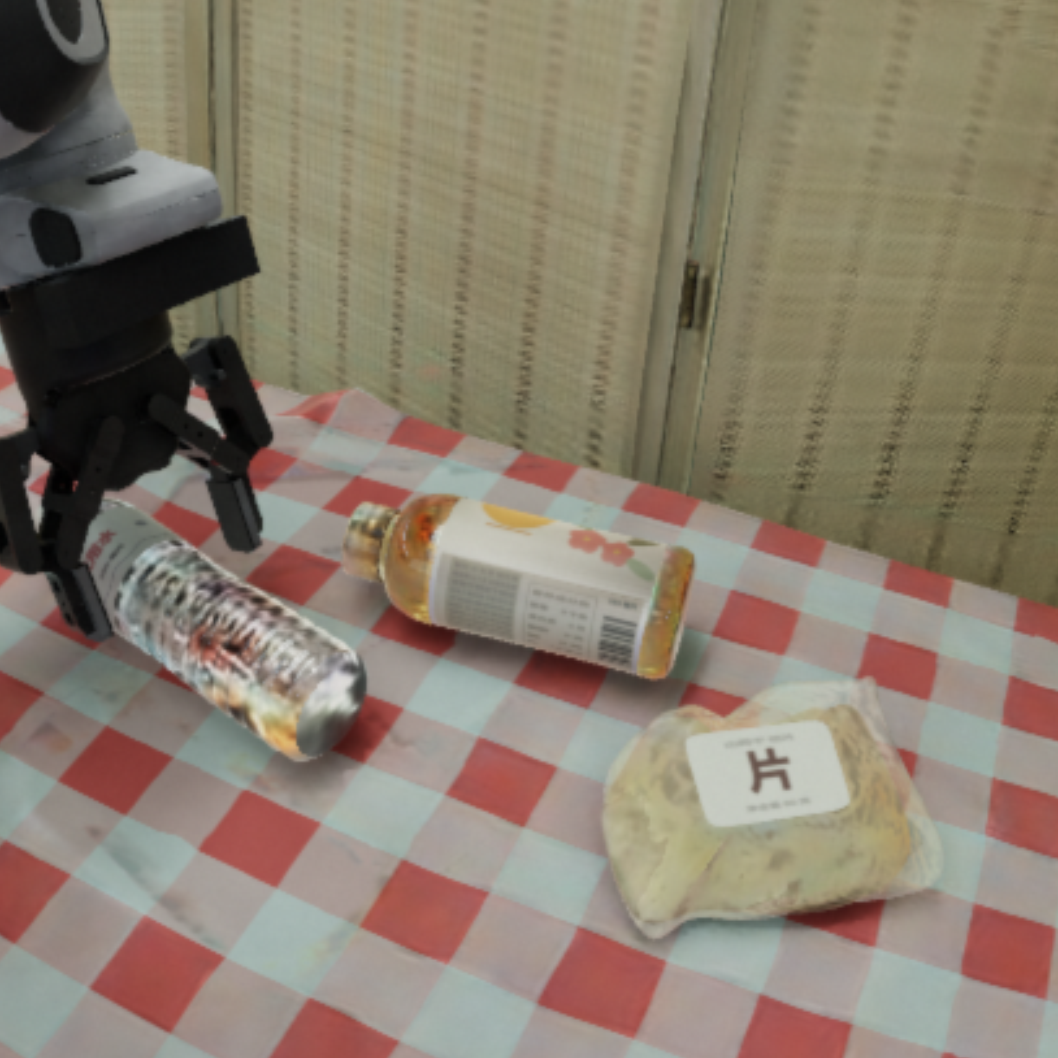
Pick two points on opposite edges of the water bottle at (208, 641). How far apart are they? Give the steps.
True size ≈ 5.4 cm
Endpoints: (183, 680), (247, 582)
Apparent size = √((247 − 183)² + (680 − 582)²) = 117 px
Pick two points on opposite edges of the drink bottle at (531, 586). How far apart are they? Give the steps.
True size ≈ 6.2 cm
Endpoints: (517, 644), (548, 519)
Apparent size = √((548 − 517)² + (644 − 519)²) = 129 px
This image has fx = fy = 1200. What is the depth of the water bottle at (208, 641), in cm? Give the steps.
Depth = focal length × true size / apparent size = 1200 × 5.4 / 117 = 55.4 cm
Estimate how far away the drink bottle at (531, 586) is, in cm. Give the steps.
Depth = focal length × true size / apparent size = 1200 × 6.2 / 129 = 57.7 cm
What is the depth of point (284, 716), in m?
0.487
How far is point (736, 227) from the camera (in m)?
0.682
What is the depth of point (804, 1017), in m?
0.441
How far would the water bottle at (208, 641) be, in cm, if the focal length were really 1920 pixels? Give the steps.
Depth = focal length × true size / apparent size = 1920 × 5.4 / 117 = 88.6 cm
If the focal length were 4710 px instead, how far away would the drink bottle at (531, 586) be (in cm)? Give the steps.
Depth = focal length × true size / apparent size = 4710 × 6.2 / 129 = 226.4 cm
